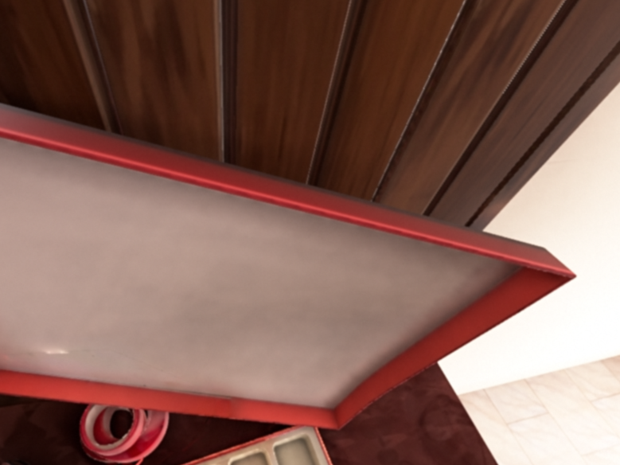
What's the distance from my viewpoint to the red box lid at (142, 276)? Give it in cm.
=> roughly 16.4 cm
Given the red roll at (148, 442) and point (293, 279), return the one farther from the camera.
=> the red roll at (148, 442)
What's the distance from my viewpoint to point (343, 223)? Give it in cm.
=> roughly 16.5 cm
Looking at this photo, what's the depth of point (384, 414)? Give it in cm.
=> roughly 34.0 cm
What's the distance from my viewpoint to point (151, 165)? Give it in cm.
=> roughly 10.9 cm
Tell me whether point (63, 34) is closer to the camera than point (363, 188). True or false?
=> true
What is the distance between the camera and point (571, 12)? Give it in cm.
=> roughly 20.2 cm
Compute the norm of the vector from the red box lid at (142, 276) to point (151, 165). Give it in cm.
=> roughly 8.5 cm
